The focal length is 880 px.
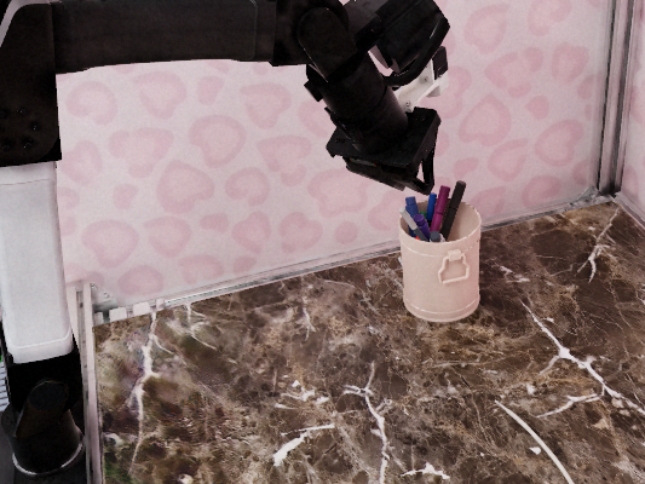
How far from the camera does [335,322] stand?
3.409 feet

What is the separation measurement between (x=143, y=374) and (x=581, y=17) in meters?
0.701

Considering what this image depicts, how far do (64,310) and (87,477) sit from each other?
18.4 centimetres

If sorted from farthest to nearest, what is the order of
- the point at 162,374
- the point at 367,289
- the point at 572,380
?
the point at 367,289 > the point at 162,374 > the point at 572,380

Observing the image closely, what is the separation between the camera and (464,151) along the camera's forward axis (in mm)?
1197

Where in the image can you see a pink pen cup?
(433, 297)

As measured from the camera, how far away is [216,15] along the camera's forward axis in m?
0.691

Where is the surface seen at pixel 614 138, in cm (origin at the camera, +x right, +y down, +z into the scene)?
(39.5, -14.0, 120.2)

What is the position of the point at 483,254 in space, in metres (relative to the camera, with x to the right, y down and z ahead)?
(0.204, 0.016, 1.121)

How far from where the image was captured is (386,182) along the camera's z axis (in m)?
0.913

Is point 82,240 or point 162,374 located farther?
point 82,240

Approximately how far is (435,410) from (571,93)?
1.680 feet

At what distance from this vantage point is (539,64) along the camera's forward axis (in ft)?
3.776

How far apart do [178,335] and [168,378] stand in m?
0.072

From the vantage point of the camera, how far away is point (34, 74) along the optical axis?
0.636m

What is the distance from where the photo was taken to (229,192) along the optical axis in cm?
114.3

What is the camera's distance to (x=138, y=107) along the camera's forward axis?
1.051m

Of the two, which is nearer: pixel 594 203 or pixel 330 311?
pixel 330 311
